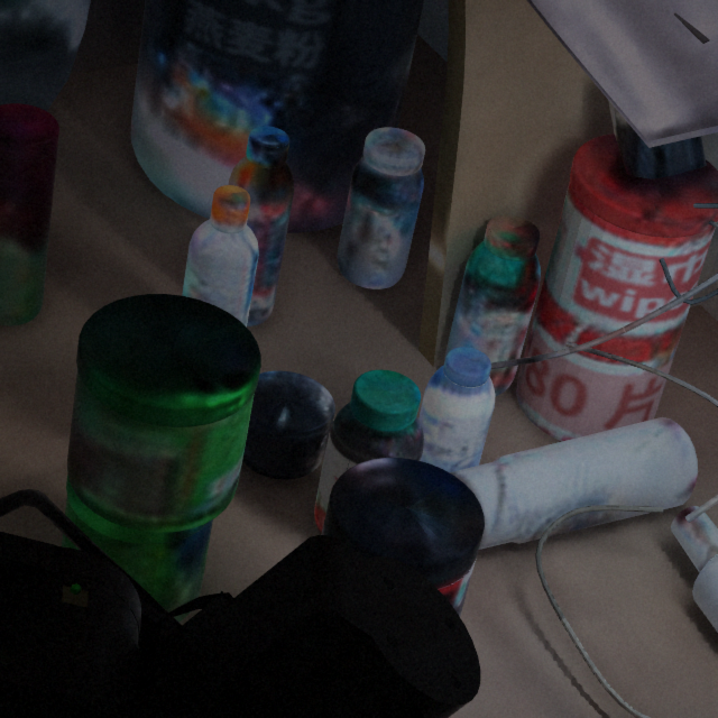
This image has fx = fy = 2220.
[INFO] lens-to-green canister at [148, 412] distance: 1.1 metres
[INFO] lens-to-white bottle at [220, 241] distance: 1.3 metres
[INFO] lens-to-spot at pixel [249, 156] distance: 1.4 metres
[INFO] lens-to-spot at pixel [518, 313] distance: 1.4 metres
